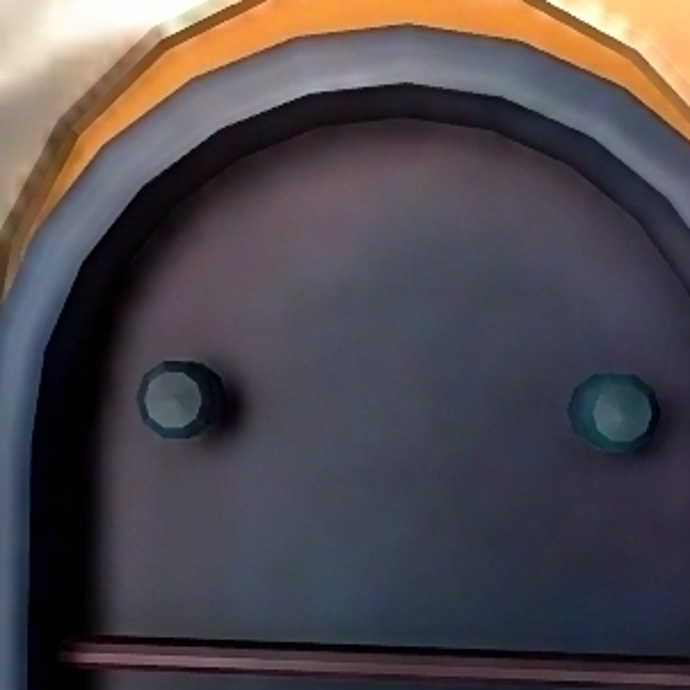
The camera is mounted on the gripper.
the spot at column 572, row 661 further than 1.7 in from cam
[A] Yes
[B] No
A
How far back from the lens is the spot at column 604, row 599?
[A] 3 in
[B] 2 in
A
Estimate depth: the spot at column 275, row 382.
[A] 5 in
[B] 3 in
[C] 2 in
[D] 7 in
B
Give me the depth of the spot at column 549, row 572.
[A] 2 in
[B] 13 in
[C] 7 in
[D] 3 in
D
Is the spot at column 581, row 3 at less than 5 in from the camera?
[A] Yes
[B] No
A
